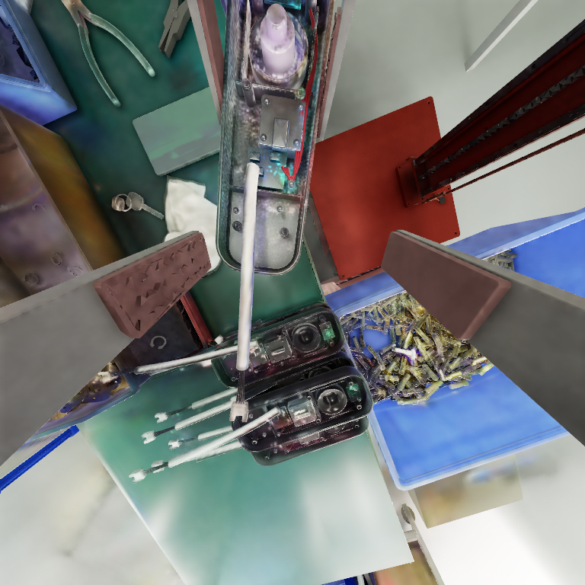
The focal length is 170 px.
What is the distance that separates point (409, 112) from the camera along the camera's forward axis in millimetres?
674

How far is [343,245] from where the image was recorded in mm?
753

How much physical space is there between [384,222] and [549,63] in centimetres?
44.5

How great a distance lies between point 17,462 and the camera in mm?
253

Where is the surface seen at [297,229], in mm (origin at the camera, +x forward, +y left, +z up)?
(157, -5, 58)

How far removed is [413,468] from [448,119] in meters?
1.533

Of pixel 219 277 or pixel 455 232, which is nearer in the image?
pixel 219 277

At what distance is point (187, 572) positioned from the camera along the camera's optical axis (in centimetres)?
40.6

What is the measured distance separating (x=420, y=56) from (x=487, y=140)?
2.881ft

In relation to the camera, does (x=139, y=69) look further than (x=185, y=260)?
Yes

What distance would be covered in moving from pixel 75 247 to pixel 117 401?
0.227m

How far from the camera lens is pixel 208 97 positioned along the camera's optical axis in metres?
0.245

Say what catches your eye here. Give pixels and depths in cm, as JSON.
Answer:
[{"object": "black open casing", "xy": [287, 411], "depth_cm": 26.0}, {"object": "brown tray", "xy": [19, 129], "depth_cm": 20.7}]

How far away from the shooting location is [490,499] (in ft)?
3.114

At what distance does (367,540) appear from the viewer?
0.401 meters

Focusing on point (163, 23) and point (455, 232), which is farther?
point (455, 232)

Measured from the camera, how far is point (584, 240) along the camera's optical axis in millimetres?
377

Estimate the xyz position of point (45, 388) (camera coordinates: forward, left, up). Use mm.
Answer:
(34, 49, -19)
